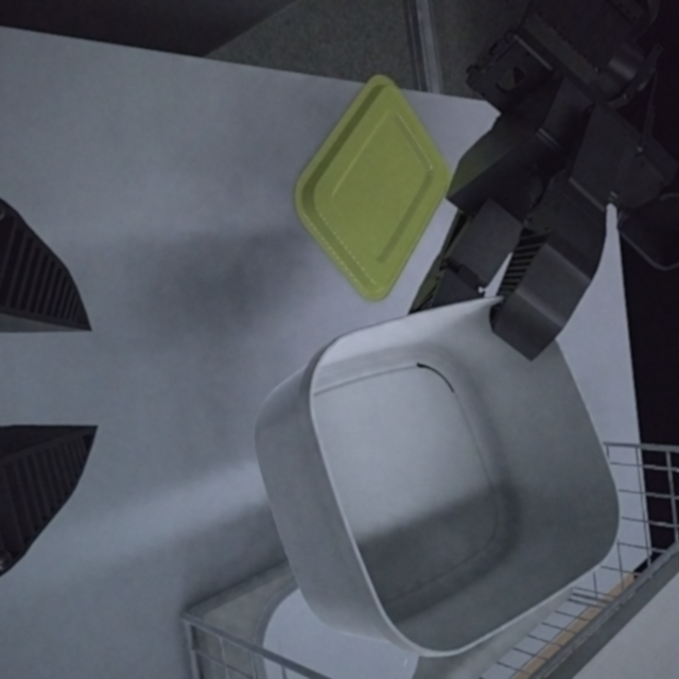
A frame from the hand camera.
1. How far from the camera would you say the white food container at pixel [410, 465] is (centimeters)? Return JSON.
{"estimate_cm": 31.0}
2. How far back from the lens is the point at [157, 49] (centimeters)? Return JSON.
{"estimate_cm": 45.7}
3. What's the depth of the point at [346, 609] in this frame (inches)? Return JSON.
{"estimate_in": 9.4}
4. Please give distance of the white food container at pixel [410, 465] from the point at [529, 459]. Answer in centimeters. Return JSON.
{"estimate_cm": 5.5}
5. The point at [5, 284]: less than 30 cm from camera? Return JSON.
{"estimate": true}
